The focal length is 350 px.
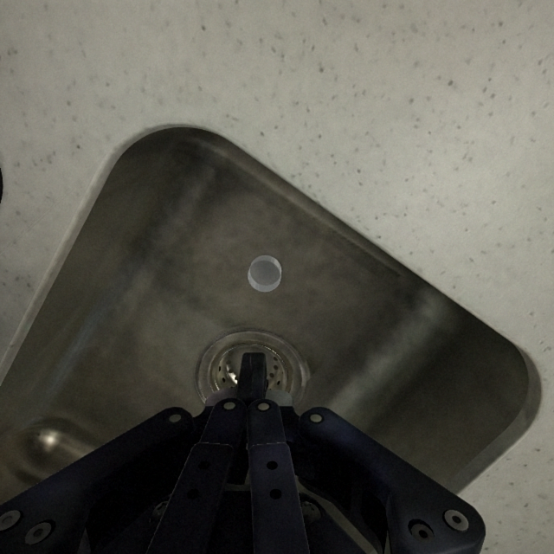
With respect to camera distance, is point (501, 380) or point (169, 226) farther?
point (169, 226)

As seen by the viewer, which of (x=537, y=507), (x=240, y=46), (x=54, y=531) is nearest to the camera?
(x=54, y=531)

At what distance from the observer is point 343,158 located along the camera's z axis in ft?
0.522

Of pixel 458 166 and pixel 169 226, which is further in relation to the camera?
pixel 169 226

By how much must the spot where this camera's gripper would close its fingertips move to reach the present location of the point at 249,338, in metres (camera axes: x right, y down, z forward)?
(-0.017, 0.016, 0.181)

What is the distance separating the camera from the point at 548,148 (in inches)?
6.12

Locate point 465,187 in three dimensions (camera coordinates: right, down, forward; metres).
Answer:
(0.086, -0.041, 0.161)

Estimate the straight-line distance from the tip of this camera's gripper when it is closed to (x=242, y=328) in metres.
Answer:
0.178

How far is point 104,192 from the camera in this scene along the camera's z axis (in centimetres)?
20.3

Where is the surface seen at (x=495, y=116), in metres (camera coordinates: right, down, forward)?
(0.094, -0.069, 0.152)

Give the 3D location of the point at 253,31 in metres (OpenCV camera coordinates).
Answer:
(-0.010, -0.101, 0.145)

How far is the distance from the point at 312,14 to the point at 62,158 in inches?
4.95

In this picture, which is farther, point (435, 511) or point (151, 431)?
point (151, 431)

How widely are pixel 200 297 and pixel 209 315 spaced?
0.067 ft

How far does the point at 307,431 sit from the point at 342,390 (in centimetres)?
26.3

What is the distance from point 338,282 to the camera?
33.1cm

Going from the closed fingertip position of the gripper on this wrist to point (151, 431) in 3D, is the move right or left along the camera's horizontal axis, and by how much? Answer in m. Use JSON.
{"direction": "left", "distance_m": 0.030}

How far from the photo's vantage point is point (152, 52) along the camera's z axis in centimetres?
14.8

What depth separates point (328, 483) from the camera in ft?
0.400

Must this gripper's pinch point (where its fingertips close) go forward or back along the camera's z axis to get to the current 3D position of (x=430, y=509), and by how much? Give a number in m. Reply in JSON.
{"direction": "back", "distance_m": 0.084}

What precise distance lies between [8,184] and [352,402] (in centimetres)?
32.9

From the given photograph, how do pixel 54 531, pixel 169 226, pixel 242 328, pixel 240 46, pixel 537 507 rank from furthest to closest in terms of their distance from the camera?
pixel 242 328 → pixel 169 226 → pixel 537 507 → pixel 240 46 → pixel 54 531

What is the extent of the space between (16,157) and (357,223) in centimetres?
16.1

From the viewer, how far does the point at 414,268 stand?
17.3 centimetres

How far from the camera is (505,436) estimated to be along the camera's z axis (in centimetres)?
20.9

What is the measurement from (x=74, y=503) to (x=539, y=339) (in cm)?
21.1

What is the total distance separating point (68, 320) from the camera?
0.965ft
